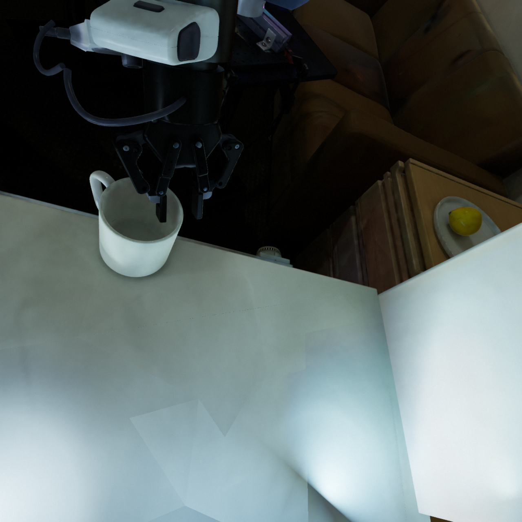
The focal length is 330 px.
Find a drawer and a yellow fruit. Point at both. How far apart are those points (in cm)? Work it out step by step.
Drawer: at (346, 250), depth ≈ 110.6 cm
Yellow fruit: at (470, 219), depth ≈ 81.4 cm
Difference across the image ≈ 24.1 cm
Depth difference = 110.6 - 81.4 = 29.2 cm
Total distance = sqrt(difference across the image^2 + depth difference^2) = sqrt(24.1^2 + 29.2^2) = 37.9 cm
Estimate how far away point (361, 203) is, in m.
1.09
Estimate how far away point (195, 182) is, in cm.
39.8
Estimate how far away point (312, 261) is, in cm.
132.1
